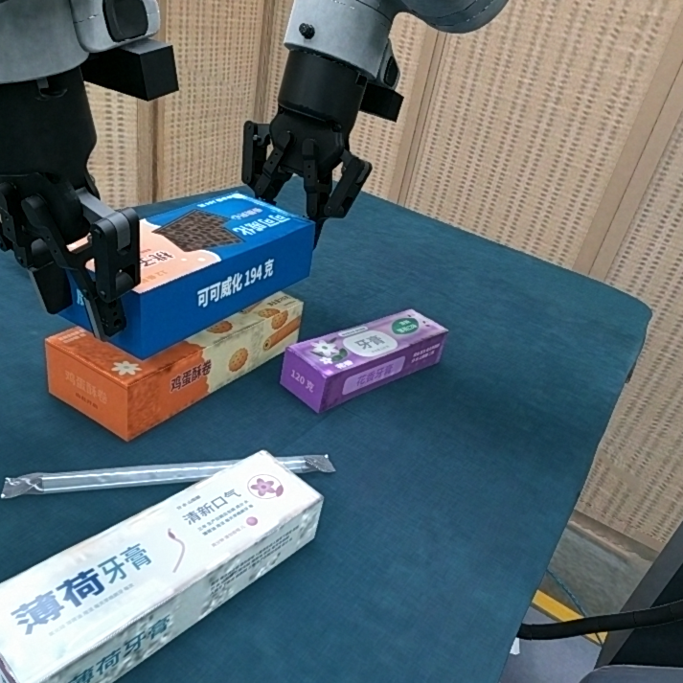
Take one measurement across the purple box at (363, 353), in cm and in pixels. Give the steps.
Physical span ~ 6.6 cm
Endpoints: (354, 326), (374, 387)
Span in pixels = sqrt((374 - 354)**2 + (387 - 326)**2) = 64 px
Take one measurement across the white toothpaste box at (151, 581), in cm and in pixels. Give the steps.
Physical span ~ 7.1 cm
Endpoints: (115, 525), (184, 630)
Span in pixels = sqrt((184 - 115)**2 + (630 - 525)**2) = 126 px
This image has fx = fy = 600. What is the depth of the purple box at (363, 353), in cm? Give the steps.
Depth = focal length * physical span / span in pixels = 600 * 6.6 / 64 = 61.9 cm
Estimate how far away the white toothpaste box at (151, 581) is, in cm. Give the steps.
Depth = focal length * physical span / span in pixels = 600 * 7.1 / 126 = 33.8 cm
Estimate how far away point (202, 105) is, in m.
1.40
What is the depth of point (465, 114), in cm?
144.4
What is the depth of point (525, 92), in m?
1.34
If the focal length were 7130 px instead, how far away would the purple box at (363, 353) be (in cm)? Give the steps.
Depth = focal length * physical span / span in pixels = 7130 * 6.6 / 64 = 735.3 cm
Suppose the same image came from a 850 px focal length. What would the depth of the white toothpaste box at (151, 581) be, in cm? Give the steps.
Depth = focal length * physical span / span in pixels = 850 * 7.1 / 126 = 47.9 cm
